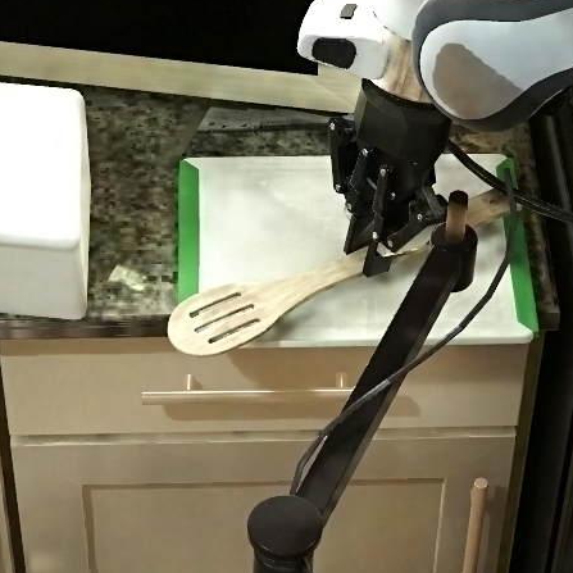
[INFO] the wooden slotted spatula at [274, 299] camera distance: 1.67 m
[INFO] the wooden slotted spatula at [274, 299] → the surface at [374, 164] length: 0.13 m
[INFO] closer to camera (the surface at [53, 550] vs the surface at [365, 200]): the surface at [365, 200]
